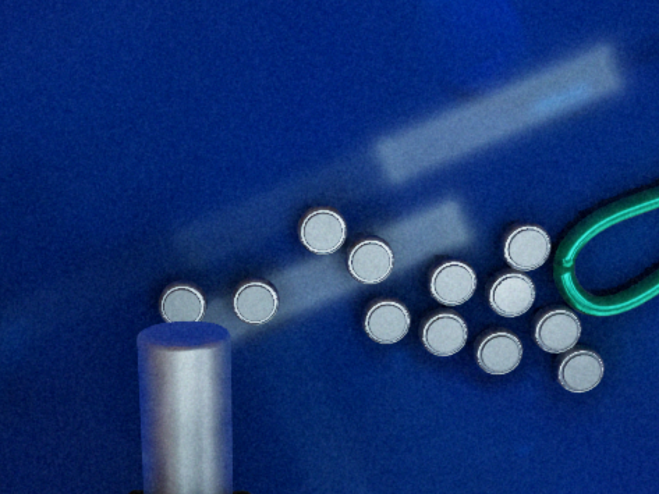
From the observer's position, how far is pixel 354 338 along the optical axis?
0.557ft

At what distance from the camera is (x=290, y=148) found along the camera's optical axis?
0.16 meters

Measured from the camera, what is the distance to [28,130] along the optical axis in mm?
157

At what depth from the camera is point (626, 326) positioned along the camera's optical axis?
0.17 meters

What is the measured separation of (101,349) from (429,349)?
0.217 feet

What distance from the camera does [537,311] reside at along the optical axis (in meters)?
0.17

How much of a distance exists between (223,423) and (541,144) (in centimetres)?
8.8

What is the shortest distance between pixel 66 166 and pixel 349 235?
0.06 m

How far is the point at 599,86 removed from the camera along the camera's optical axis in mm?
163

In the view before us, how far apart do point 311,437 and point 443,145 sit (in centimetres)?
6.5

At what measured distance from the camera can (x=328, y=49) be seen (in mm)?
158

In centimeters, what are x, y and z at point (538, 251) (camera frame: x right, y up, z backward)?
(4.0, -0.1, -16.4)

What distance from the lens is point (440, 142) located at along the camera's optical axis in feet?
0.53

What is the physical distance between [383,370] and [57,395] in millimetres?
67

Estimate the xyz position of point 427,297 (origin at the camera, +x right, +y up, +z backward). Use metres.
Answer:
(0.019, -0.010, -0.169)

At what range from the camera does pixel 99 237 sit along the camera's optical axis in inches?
6.37

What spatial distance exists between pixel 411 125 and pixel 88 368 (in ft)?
0.26

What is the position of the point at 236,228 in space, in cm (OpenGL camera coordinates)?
(-1.8, 0.4, -16.3)
